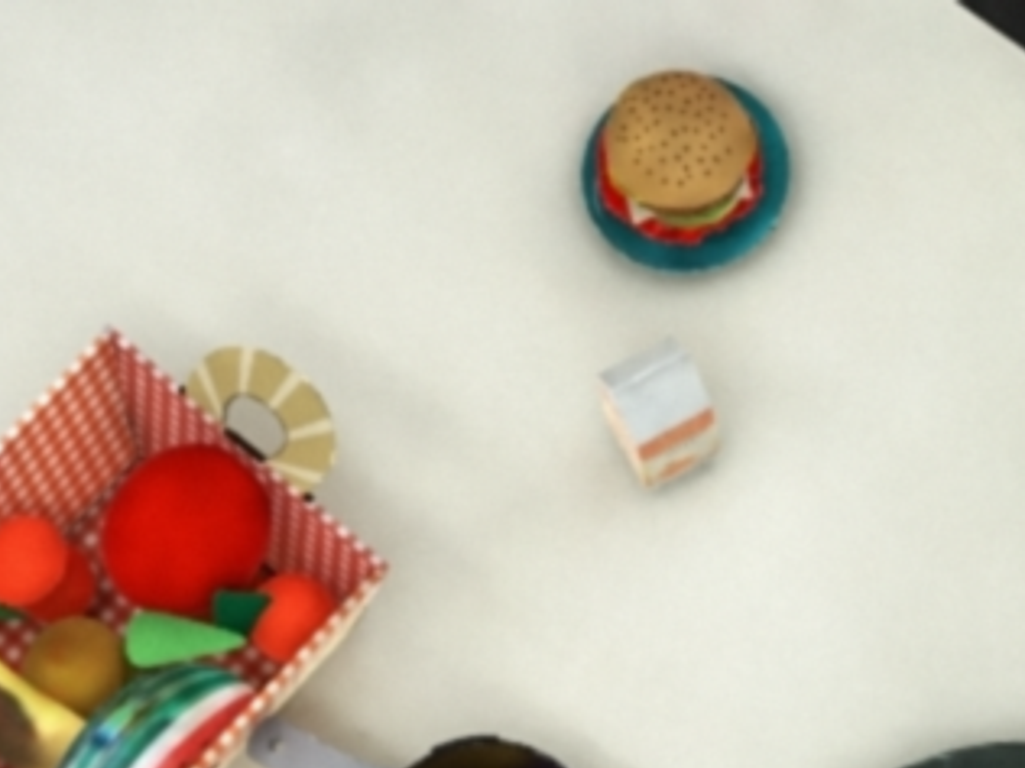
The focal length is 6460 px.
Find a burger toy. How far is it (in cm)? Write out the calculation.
Position in the image: (653, 140)
Opposite edges: (679, 71), (679, 243)
Size in pixels = 243 − 71 = 172 px
Actual size ≈ 8.3 cm
Depth = focal length × actual size / size in pixels = 6460 × 8.3 / 172 = 311.7 cm
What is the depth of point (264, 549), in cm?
298.0
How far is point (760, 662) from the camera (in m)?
3.022
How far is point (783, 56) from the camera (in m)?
3.085
